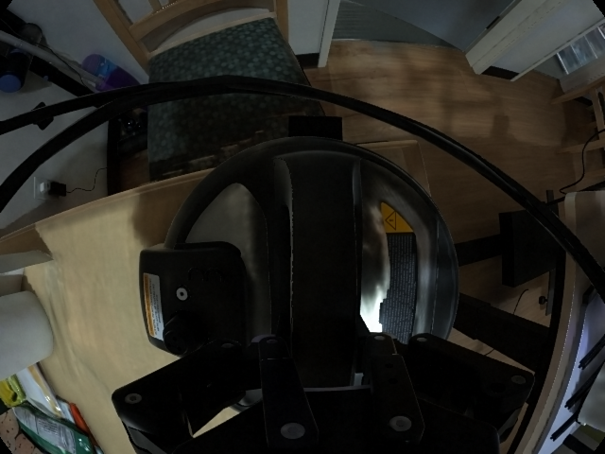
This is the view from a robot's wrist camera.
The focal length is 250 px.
- point (136, 165) depth: 0.96m
- point (458, 175) camera distance: 1.03m
- camera range to point (207, 165): 0.52m
- depth offset point (519, 60) relative to point (226, 334): 0.67m
- range to point (473, 330): 0.50m
